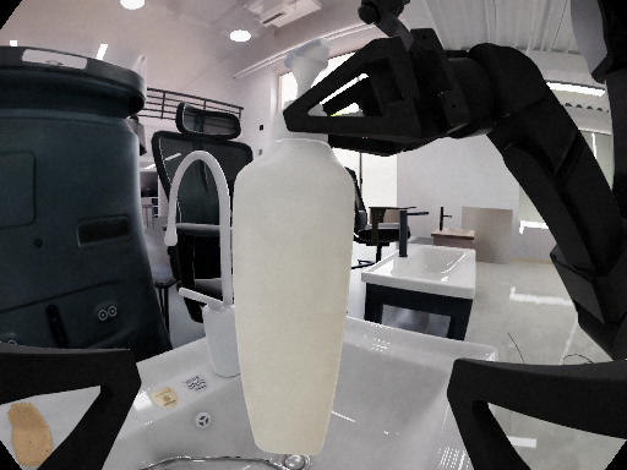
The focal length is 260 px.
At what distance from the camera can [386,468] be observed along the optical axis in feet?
0.92

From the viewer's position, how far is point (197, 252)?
87.1 cm

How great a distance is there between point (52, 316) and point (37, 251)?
4.64 inches

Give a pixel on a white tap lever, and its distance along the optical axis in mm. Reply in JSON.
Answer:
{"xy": [211, 301], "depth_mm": 335}

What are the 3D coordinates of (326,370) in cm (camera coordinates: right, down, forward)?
(0.8, 8.2, 14.2)

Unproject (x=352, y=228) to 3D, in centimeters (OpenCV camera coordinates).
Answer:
(2.0, -0.4, 13.5)

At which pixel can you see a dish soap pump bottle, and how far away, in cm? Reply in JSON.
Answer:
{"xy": [287, 394], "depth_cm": 14.5}

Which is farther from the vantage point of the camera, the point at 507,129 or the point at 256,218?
the point at 507,129

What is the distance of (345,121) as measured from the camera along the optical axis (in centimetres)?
13.9

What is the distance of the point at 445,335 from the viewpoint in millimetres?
1008

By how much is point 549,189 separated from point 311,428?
262 mm

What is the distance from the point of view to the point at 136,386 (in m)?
0.06

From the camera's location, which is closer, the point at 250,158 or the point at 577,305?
the point at 577,305

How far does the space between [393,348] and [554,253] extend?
322mm

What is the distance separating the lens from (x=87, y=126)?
32.3 cm

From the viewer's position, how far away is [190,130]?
0.94 metres

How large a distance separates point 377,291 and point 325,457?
0.64m

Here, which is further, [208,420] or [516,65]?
[208,420]

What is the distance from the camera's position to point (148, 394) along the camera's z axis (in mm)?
272
